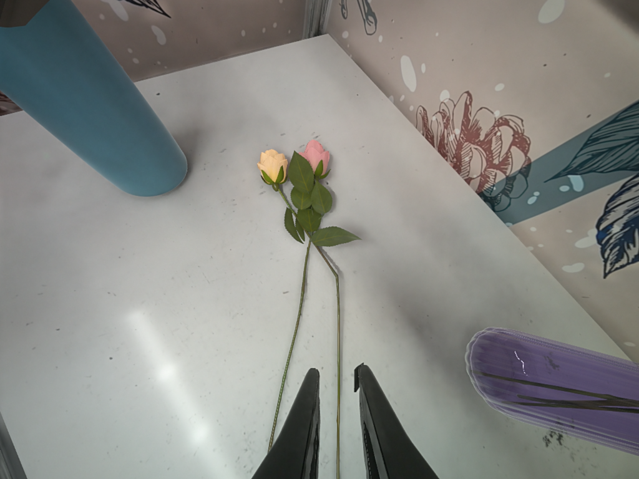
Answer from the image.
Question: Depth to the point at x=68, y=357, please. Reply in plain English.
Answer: Close to 218 millimetres.

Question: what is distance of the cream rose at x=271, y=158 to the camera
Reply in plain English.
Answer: Around 299 millimetres.

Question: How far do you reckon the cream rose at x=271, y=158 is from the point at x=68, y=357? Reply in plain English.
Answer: ~326 millimetres

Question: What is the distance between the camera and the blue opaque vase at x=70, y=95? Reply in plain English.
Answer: Somewhere near 158 millimetres.

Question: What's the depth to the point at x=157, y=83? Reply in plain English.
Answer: Roughly 347 millimetres from the viewpoint.

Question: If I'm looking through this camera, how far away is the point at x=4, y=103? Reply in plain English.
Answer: Somewhere near 320 millimetres.

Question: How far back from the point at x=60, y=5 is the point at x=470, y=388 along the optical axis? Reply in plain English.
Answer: It's 150 millimetres deeper.

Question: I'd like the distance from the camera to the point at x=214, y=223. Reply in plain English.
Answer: I'd say 291 millimetres.

